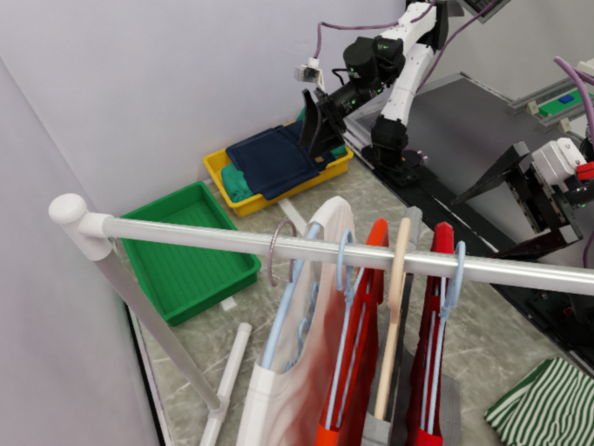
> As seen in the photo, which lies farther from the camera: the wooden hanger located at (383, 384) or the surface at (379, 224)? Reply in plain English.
Between the wooden hanger located at (383, 384) and the surface at (379, 224), the more distant from the lens is the surface at (379, 224).
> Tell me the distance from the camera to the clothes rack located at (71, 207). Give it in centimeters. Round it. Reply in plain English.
The clothes rack located at (71, 207) has a depth from the camera of 36 cm.
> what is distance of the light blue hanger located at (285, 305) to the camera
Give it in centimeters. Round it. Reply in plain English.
The distance from the camera to the light blue hanger located at (285, 305) is 36 cm.
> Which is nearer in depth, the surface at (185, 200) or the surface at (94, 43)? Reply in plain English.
From the camera's viewpoint, the closer of the surface at (185, 200) and the surface at (94, 43) is the surface at (94, 43).
